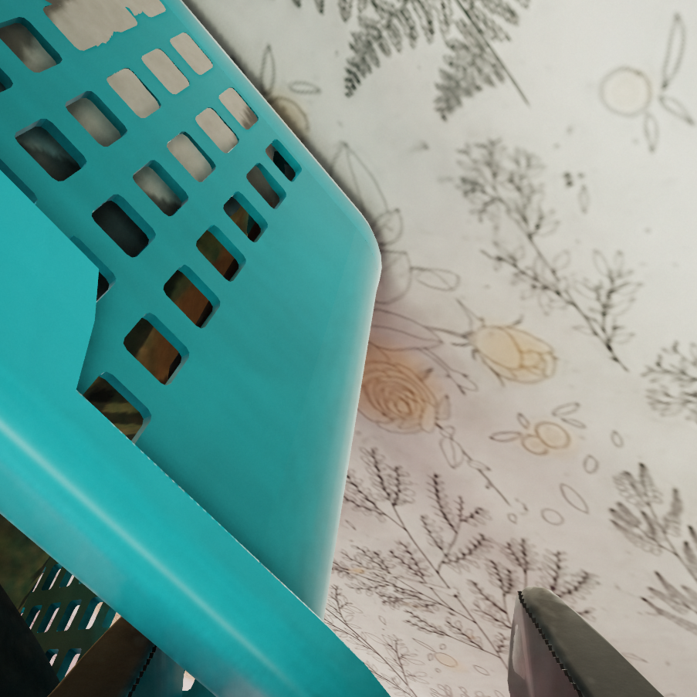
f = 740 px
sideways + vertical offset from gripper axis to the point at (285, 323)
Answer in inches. Left 0.4 inches; up 1.3 inches
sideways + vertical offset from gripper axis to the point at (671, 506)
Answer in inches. Right 3.2 inches; down 1.3 inches
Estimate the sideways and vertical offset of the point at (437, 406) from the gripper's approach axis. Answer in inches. Right 1.0 inches; down 0.7 inches
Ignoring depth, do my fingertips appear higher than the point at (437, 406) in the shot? No
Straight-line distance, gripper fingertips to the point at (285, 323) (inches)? 1.7 inches
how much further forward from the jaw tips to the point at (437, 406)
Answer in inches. 3.5 inches
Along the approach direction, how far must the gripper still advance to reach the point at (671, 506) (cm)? 6.7 centimetres
